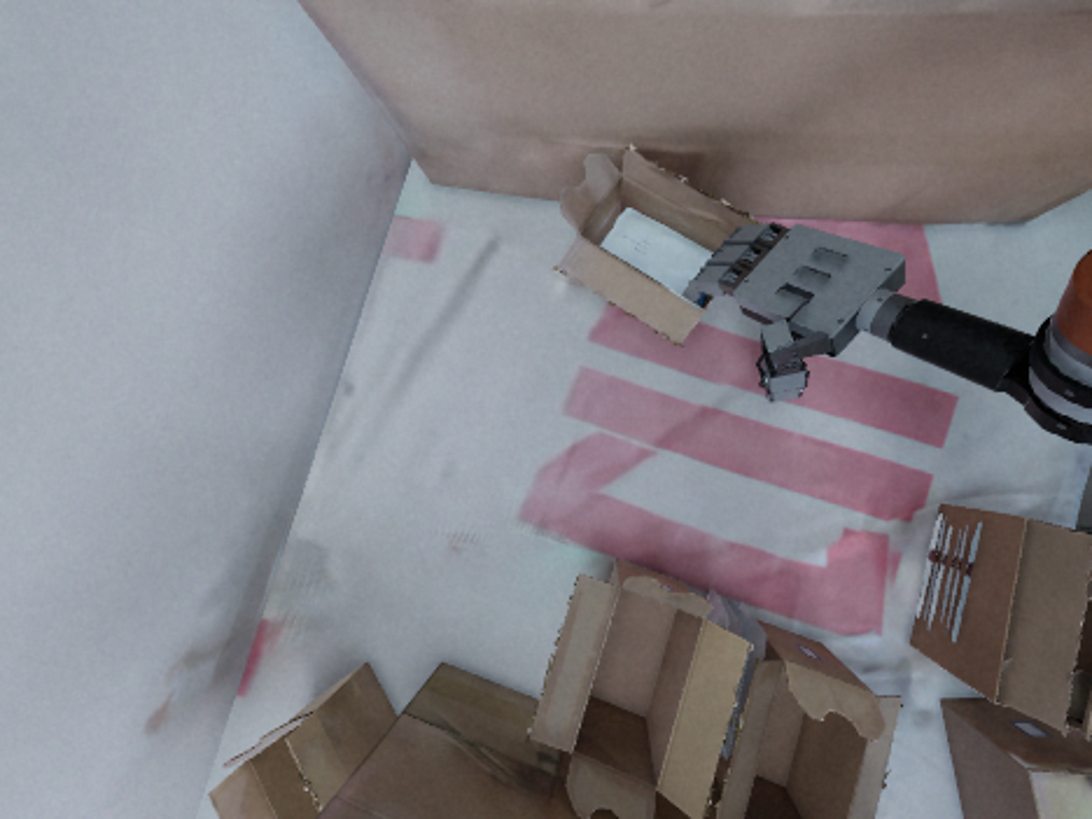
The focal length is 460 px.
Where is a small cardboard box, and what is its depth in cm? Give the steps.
Position in the image: (1025, 635)
Edges: (1002, 704), (1037, 520)
Span in pixels = sqrt((1037 - 1002)^2 + (704 - 520)^2) = 187 px
Real span: about 21.0 cm
Depth = focal length * real span / span in pixels = 460 * 21.0 / 187 = 51.7 cm
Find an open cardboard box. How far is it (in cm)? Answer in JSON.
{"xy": [822, 726], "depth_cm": 61.6}
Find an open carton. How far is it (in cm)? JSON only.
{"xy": [698, 215], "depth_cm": 63.4}
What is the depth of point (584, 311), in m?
0.785
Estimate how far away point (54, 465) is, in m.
0.421
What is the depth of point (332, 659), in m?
0.751
